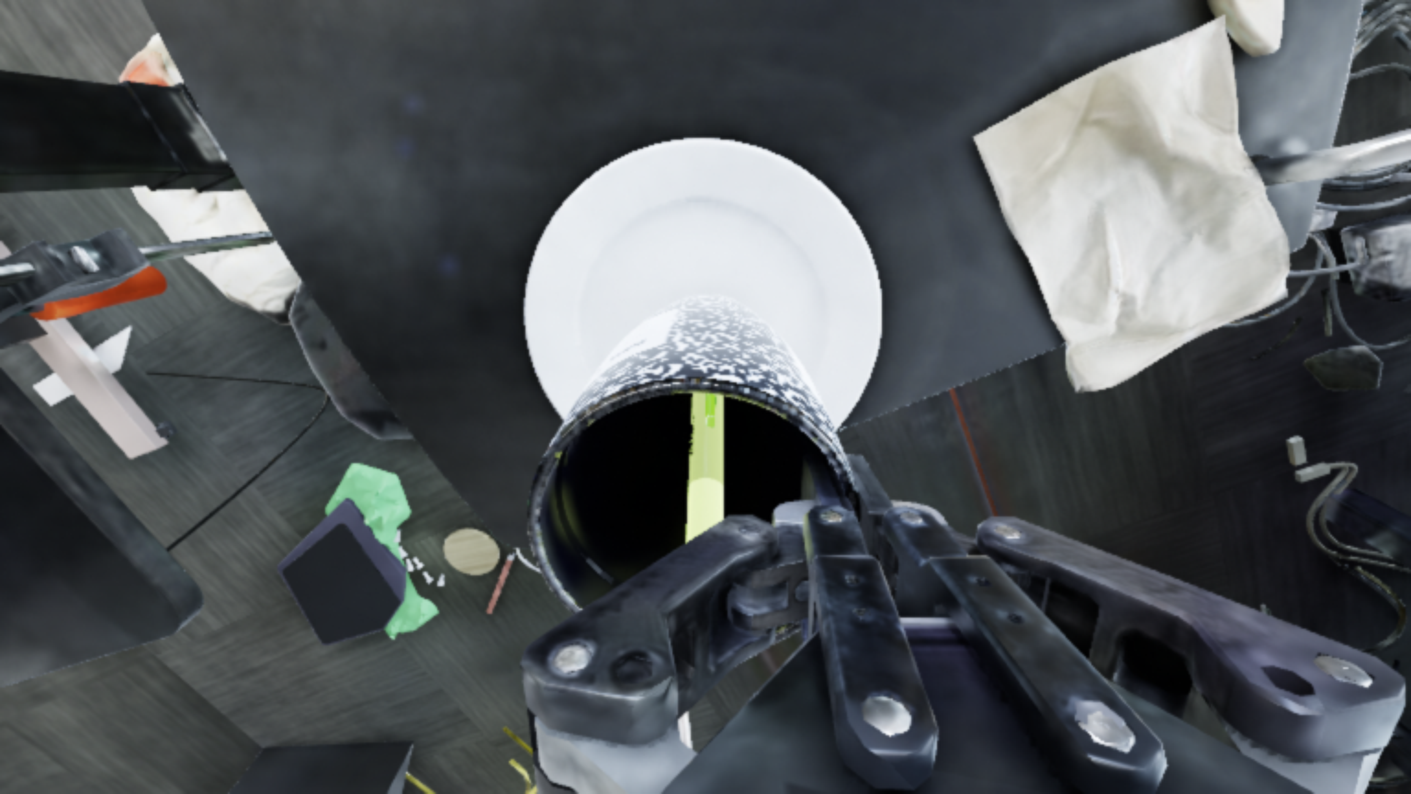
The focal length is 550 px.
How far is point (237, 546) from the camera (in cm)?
126.4
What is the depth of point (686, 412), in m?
0.282
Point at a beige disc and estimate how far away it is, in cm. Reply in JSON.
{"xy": [474, 543], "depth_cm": 122.9}
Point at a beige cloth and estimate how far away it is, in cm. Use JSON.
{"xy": [1160, 236], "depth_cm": 27.9}
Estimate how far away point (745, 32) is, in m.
0.252
